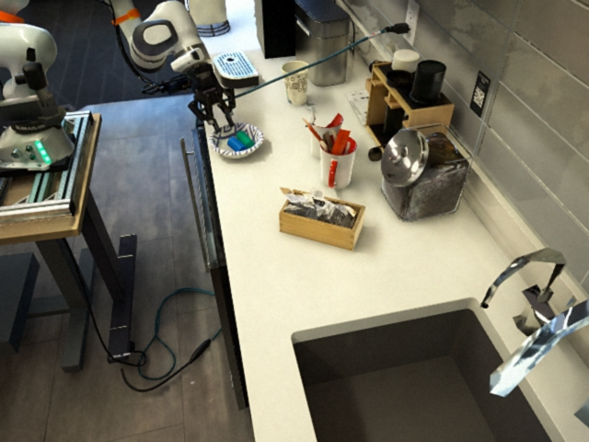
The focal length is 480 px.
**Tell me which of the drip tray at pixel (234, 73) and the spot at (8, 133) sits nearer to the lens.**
the spot at (8, 133)

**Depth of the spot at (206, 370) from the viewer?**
about 181 cm

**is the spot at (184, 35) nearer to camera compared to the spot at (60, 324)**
yes

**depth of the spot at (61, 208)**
about 131 cm

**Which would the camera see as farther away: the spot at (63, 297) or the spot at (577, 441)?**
the spot at (63, 297)

